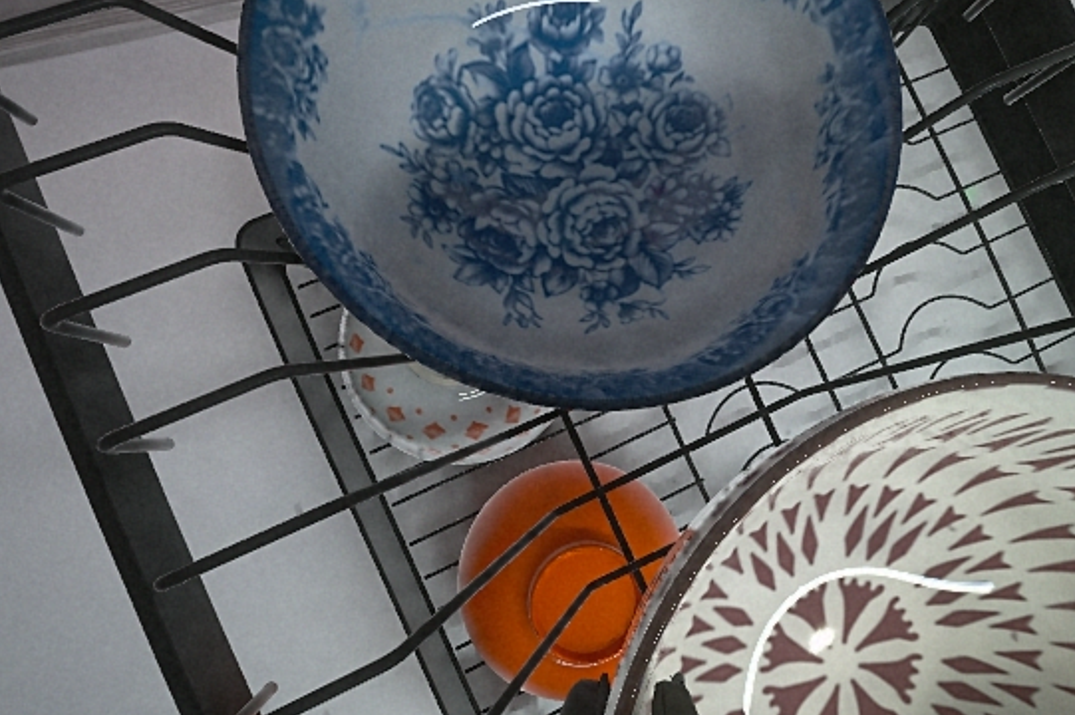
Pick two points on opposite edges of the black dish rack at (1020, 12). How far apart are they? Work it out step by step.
Actual size ≈ 20.7 cm
Edges: (71, 459), (1074, 11)
Size in pixels = √((1074 − 71)² + (459 − 11)²) = 1099 px
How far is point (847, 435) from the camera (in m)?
0.083
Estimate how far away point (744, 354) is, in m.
0.119
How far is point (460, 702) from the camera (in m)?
0.298
